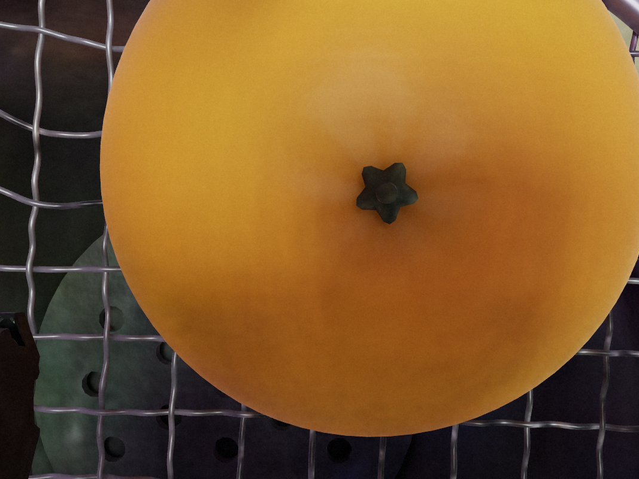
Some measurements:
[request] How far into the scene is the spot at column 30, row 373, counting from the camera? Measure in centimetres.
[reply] Close to 9.1 centimetres.
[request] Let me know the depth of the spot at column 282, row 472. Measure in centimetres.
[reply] Approximately 21.4 centimetres.
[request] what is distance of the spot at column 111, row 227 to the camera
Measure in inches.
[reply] Looks like 3.3 inches.
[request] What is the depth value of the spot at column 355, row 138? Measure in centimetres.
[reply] Depth: 6.6 centimetres.
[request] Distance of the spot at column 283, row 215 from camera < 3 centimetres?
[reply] Nope.
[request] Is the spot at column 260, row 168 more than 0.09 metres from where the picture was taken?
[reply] Nope.
